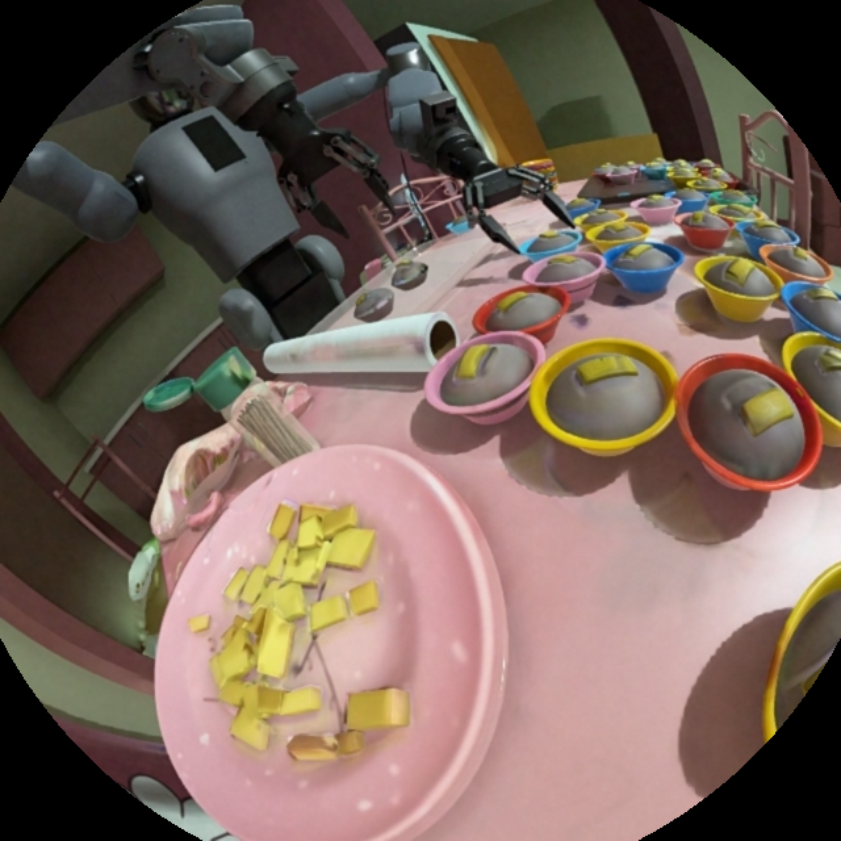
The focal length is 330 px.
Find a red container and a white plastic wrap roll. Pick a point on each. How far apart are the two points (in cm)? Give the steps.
Red container: at (766, 440), depth ≈ 7.2 cm
White plastic wrap roll: at (384, 343), depth ≈ 25.7 cm
Offset in the image plane ≈ 17.3 cm
Depth offset = 25.7 − 7.2 = 18.5 cm
Straight-line distance = √(offset in the image plane² + depth offset²) = √(17.3² + 18.5²) = 25.3 cm
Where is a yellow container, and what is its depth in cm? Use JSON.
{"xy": [735, 284], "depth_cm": 13.1}
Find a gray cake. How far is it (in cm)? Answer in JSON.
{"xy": [418, 273], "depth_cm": 43.6}
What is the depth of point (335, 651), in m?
0.123
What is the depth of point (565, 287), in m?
0.230
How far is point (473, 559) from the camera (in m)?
0.114
